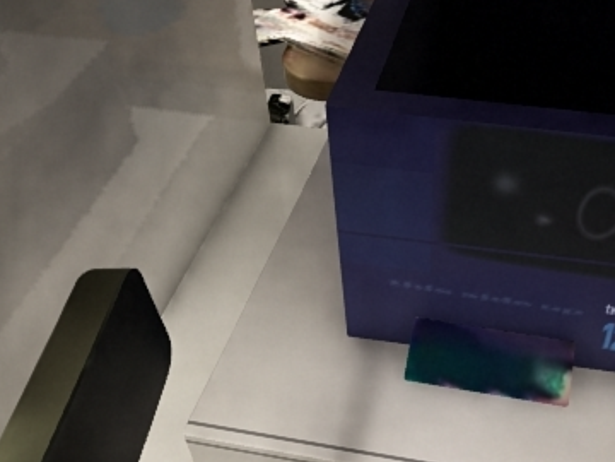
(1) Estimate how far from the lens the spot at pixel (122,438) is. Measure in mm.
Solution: approximately 109mm
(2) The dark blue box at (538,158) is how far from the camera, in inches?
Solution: approximately 8.0in
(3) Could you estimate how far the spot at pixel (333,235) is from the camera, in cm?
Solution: approximately 32.1cm
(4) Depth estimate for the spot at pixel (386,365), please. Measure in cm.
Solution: approximately 27.4cm
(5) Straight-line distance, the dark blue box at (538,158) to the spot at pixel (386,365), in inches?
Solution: approximately 4.0in
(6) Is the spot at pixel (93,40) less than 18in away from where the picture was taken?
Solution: yes
